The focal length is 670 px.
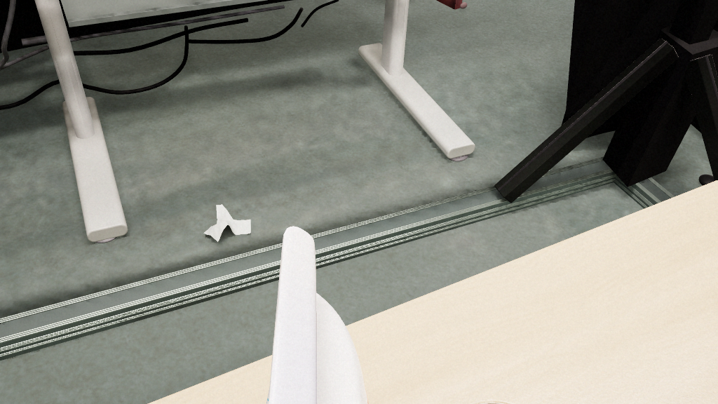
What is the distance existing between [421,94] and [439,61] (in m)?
0.250

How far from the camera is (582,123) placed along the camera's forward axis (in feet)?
4.127

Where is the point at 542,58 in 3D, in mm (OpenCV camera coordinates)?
(510, -399, 1865)

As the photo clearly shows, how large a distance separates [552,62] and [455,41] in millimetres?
278

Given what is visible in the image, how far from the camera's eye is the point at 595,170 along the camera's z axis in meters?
1.430

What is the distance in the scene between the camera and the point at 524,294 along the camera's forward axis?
0.338m

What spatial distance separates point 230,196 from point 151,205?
0.153m

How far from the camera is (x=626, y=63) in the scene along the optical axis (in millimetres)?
1412

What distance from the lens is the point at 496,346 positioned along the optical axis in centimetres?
31.4

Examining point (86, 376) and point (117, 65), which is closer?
point (86, 376)

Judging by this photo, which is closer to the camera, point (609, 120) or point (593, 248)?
point (593, 248)

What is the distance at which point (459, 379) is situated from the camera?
29.9cm

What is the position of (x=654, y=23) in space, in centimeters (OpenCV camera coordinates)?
(60.3, -36.4, 136.8)

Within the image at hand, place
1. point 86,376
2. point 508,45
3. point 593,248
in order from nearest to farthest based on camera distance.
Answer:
1. point 593,248
2. point 86,376
3. point 508,45

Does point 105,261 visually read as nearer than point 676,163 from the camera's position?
Yes

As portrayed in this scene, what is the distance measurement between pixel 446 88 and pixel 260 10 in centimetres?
61.0

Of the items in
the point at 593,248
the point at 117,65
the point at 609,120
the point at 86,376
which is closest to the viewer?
the point at 593,248

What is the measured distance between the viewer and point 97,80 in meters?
1.634

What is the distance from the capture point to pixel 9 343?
100.6cm

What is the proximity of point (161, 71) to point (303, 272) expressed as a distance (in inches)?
67.08

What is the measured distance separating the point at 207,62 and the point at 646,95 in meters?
1.053

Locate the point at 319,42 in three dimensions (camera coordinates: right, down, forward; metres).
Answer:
(-0.110, -0.441, 1.852)

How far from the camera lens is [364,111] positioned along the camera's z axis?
1605mm
